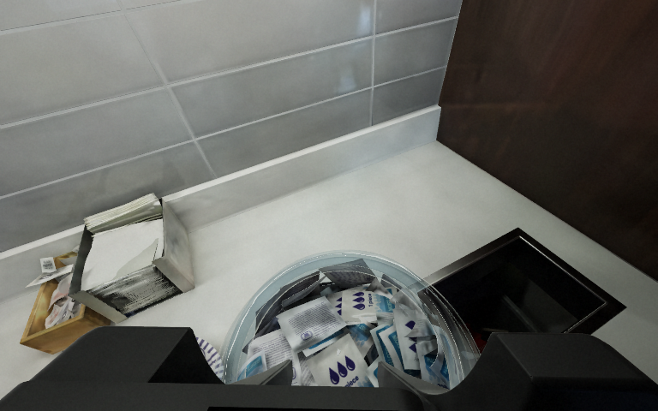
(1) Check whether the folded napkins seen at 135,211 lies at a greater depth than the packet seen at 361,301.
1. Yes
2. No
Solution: 1
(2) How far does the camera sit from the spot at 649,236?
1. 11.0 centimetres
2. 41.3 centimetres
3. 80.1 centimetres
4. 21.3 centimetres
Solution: 2
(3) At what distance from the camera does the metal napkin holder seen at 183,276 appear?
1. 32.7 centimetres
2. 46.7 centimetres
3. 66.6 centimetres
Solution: 2
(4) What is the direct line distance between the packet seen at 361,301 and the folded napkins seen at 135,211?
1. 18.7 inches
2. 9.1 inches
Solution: 1
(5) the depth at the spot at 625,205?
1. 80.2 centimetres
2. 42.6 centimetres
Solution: 2
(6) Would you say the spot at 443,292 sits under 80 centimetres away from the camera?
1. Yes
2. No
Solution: 1
